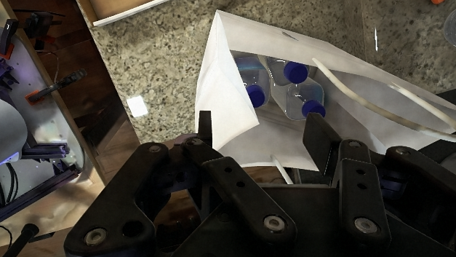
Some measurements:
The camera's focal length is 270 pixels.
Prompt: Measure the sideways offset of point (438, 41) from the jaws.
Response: right 33.2 cm

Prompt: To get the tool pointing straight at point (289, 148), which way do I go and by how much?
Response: right 6.3 cm; down 9.0 cm

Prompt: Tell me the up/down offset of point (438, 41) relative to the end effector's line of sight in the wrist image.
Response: up 0.6 cm

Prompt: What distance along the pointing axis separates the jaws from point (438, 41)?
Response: 27.9 cm

